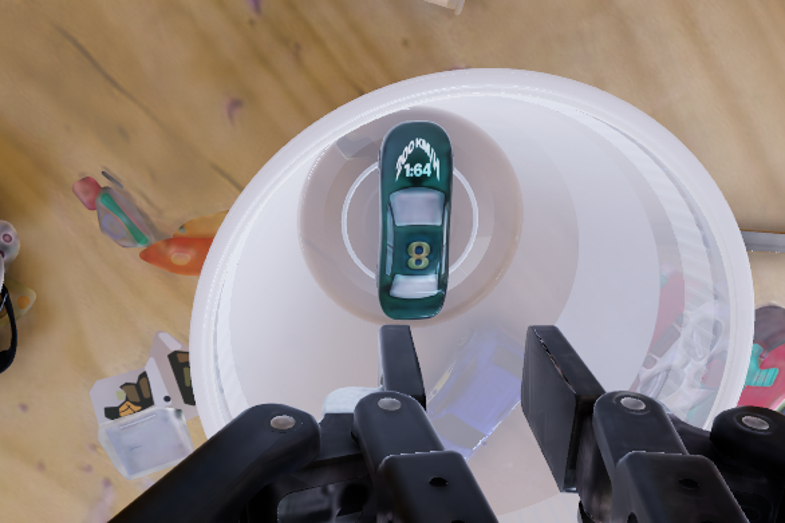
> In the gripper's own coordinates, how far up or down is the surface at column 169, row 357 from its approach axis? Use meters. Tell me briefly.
It's 0.05 m down in the gripper's frame.
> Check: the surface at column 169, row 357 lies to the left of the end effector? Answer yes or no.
yes
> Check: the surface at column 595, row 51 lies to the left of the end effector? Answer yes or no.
no
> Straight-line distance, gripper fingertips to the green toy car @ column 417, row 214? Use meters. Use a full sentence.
From the end effector fingertips to the green toy car @ column 417, row 214 it is 0.10 m.
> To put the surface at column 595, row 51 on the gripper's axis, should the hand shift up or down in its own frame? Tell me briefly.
Move up.
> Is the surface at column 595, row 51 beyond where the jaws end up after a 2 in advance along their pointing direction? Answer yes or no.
yes
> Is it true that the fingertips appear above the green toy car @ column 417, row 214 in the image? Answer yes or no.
No.
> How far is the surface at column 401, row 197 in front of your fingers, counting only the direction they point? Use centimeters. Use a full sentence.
Counting only the direction the gripper points, the surface at column 401, row 197 is ahead of the jaw tips by 10 cm.
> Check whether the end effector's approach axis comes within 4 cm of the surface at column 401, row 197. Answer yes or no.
yes
